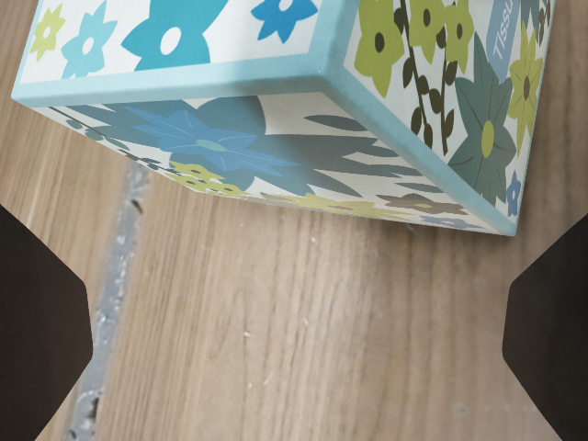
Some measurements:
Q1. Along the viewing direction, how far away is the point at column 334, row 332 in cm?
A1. 22.5 centimeters

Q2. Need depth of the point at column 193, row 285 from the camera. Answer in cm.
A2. 27.3 centimeters

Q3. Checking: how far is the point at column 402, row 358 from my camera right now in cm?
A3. 20.7 centimeters

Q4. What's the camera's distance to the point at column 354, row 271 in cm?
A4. 22.7 centimeters

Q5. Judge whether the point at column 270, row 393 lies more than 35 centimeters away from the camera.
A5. no

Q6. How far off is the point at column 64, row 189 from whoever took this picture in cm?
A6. 35.2 centimeters

